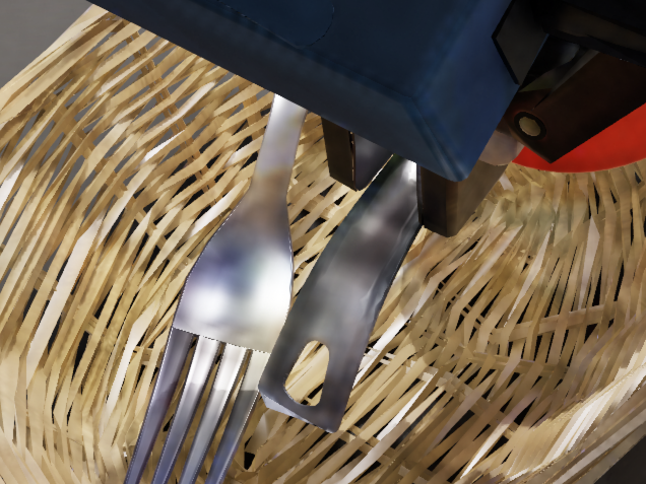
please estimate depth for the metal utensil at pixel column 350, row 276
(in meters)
0.369 m

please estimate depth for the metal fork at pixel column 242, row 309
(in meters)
0.446 m

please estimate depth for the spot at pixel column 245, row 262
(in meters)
0.447 m

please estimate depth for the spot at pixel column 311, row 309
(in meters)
0.372 m

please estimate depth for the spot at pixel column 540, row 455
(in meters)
0.410 m

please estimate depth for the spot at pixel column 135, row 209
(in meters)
0.453 m

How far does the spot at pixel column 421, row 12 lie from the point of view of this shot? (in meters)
0.157 m

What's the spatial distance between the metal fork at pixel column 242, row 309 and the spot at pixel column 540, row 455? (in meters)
0.079 m

